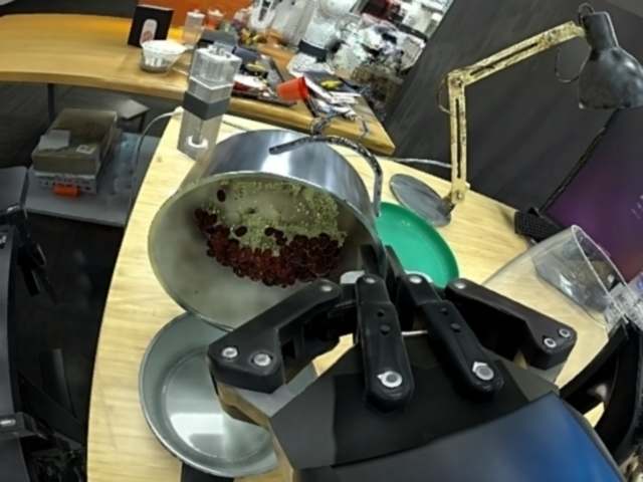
Relative to the camera, the desk lamp @ (604, 69) sits at a depth of twenty-nine centimetres.
Straight-line distance, the brown carton @ (61, 154) to the red cup @ (295, 90): one hundred one centimetres.
The image puts the silver pot @ (182, 238) at a depth of eighteen centimetres.
Comparing how far the red cup @ (295, 90) and the brown carton @ (61, 154) are from the camera, the nearer is the red cup.
